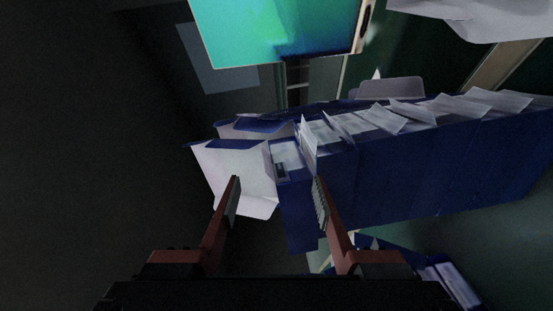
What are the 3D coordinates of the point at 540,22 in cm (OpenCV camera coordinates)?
(13.5, -6.8, 8.4)

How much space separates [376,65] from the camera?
45.5 cm

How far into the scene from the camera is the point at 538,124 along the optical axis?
0.544ft

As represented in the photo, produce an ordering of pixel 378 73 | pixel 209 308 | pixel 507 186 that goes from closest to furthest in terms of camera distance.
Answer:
pixel 209 308, pixel 507 186, pixel 378 73

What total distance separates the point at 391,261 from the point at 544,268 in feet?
1.141

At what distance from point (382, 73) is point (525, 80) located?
0.265 meters

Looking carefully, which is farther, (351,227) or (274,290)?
(351,227)

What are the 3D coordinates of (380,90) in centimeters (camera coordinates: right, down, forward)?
(17.1, -10.7, 26.8)

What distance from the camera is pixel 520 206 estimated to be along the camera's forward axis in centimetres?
22.9

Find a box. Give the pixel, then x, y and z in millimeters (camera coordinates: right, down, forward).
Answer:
(510,158), at (264, 3, 184)

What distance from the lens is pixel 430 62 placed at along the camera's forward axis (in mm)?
314

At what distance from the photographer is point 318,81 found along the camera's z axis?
0.911 metres

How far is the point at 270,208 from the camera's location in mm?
315

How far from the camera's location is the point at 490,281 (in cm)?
28.0

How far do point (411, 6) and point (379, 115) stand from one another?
11.2 centimetres

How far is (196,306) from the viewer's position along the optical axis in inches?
2.45

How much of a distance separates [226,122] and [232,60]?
15.0 cm
